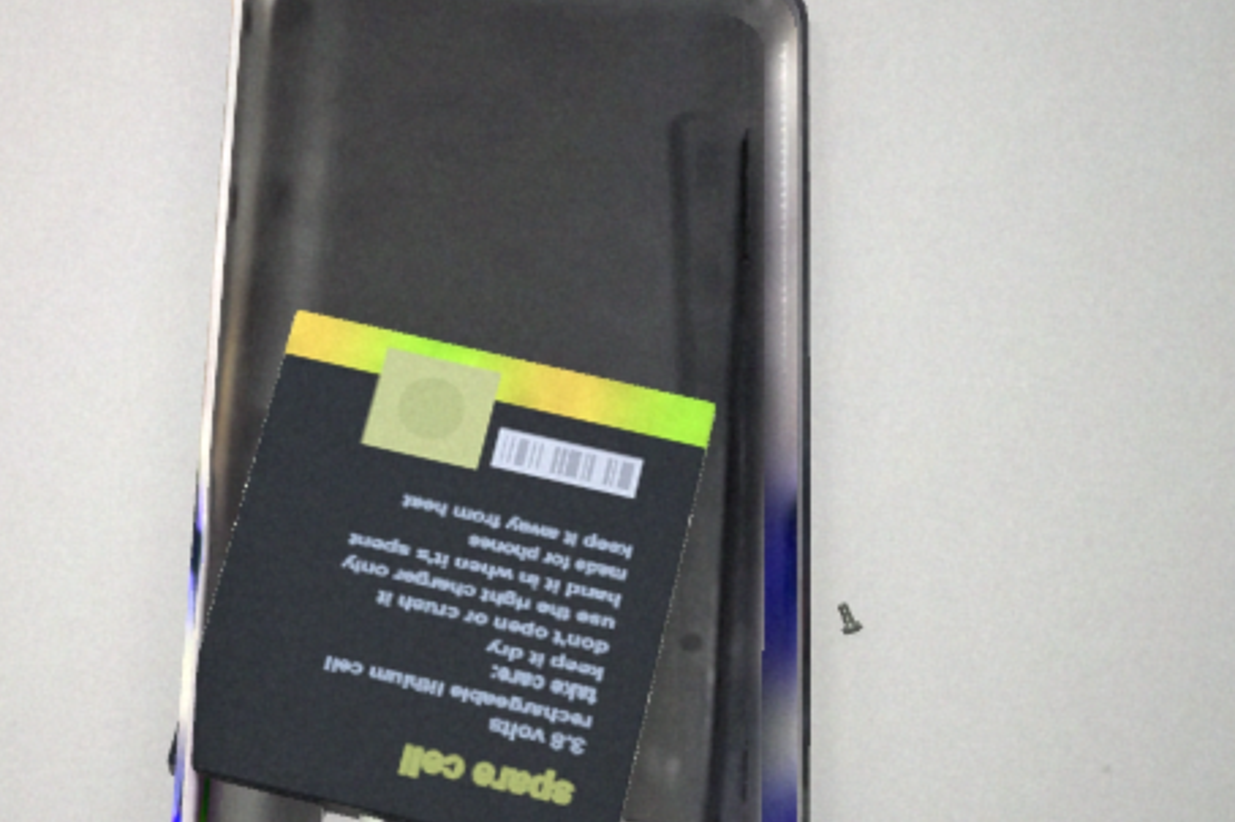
- How broad is the black battery, in millimetres?
- Measured across, the black battery comes to 52 millimetres.
